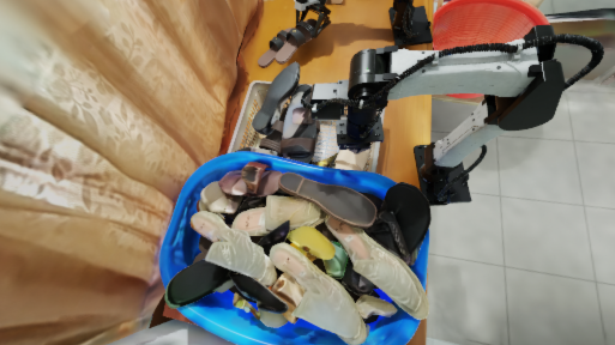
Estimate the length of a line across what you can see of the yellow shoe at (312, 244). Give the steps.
Physical size ~ 10.6 cm
Endpoints: (293, 230), (331, 258)
Size in pixels = sqrt((331 - 293)**2 + (258 - 230)**2) = 47 px
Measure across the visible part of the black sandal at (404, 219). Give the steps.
Physical size ~ 14.4 cm
Endpoints: (386, 249), (422, 193)
Size in pixels = sqrt((422 - 386)**2 + (249 - 193)**2) = 67 px
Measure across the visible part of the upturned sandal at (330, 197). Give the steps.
Physical size ~ 24.5 cm
Endpoints: (282, 173), (375, 220)
Size in pixels = sqrt((375 - 282)**2 + (220 - 173)**2) = 104 px
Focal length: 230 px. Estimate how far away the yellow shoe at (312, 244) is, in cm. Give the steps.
Distance = focal length * physical size / size in pixels = 230 * 10.6 / 47 = 51.9 cm
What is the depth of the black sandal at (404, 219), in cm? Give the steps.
Distance = focal length * physical size / size in pixels = 230 * 14.4 / 67 = 49.4 cm
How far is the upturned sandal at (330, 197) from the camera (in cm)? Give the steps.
Distance = focal length * physical size / size in pixels = 230 * 24.5 / 104 = 54.2 cm
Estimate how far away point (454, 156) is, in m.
0.548
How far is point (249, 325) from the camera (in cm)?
53.4
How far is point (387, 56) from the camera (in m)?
0.371
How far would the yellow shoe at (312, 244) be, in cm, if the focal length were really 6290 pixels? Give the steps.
Distance = focal length * physical size / size in pixels = 6290 * 10.6 / 47 = 1418.6 cm
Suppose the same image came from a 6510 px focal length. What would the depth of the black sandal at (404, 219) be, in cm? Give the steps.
Distance = focal length * physical size / size in pixels = 6510 * 14.4 / 67 = 1399.2 cm
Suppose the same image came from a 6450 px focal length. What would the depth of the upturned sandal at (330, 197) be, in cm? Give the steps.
Distance = focal length * physical size / size in pixels = 6450 * 24.5 / 104 = 1519.5 cm
